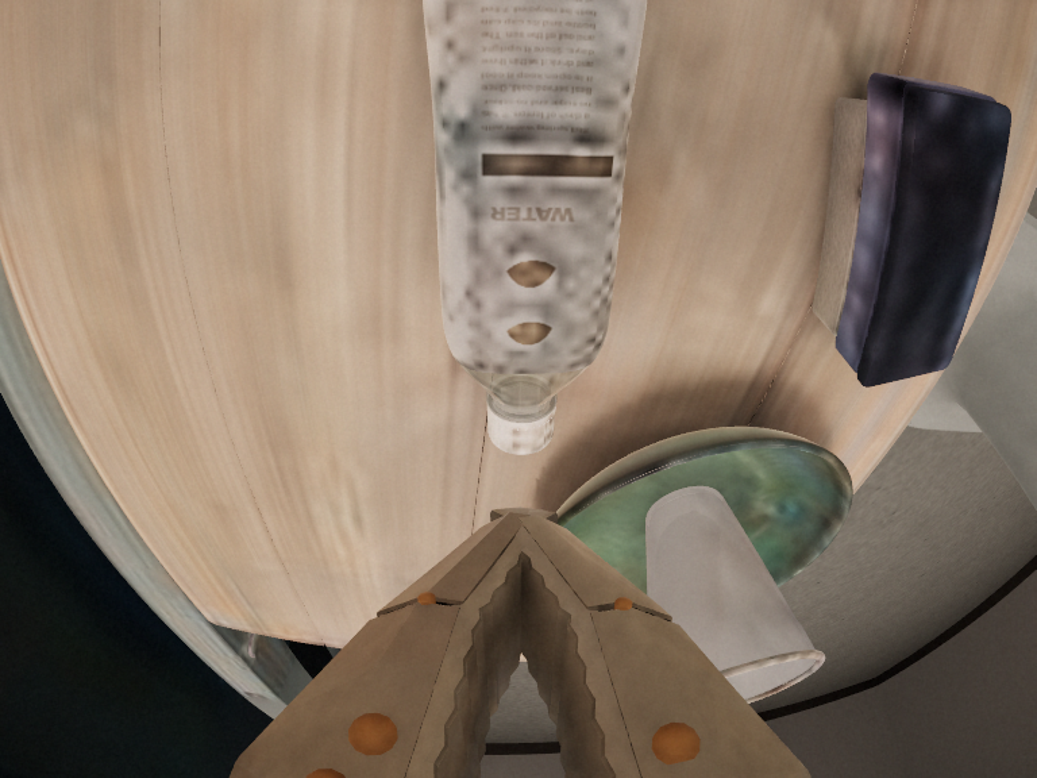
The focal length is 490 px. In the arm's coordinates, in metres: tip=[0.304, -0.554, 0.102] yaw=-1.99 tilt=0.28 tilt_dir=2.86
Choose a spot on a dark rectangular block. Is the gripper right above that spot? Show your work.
Dark rectangular block: pixel (935, 153)
Going straight down, the gripper lands at: (515, 390)
Offset right in the picture ~ 0.143 m
Offset up in the picture ~ 0.101 m
Picture right, in the arm's axes = (cos(yaw), sin(yaw)) = (cos(-1.99), sin(-1.99)) = (-0.407, -0.913)
Picture up, in the arm's axes = (-sin(yaw), cos(yaw)) = (0.913, -0.407)
Move = offset right * picture right + offset up * picture up = 0.143 * (-0.407, -0.913) + 0.101 * (0.913, -0.407) = (0.034, -0.172) m
Target = tip + move = (0.304, -0.554) + (0.034, -0.172) = (0.338, -0.726) m
Length of the move = sqrt(0.034**2 + (-0.172)**2) = 0.175 m
Lined up (within 0.02 m)? 0.175 >= 0.02, so no
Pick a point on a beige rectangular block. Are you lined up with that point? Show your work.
Beige rectangular block: pixel (852, 173)
Going straight down, the gripper lands at: (515, 390)
Offset right in the picture ~ 0.136 m
Offset up in the picture ~ 0.080 m
Picture right, in the arm's axes = (cos(yaw), sin(yaw)) = (cos(-1.99), sin(-1.99)) = (-0.407, -0.913)
Picture up, in the arm's axes = (-sin(yaw), cos(yaw)) = (0.913, -0.407)
Move = offset right * picture right + offset up * picture up = 0.136 * (-0.407, -0.913) + 0.080 * (0.913, -0.407) = (0.018, -0.157) m
Target = tip + move = (0.304, -0.554) + (0.018, -0.157) = (0.322, -0.711) m
Length of the move = sqrt(0.018**2 + (-0.157)**2) = 0.158 m
Lined up (within 0.02 m)? 0.158 >= 0.02, so no
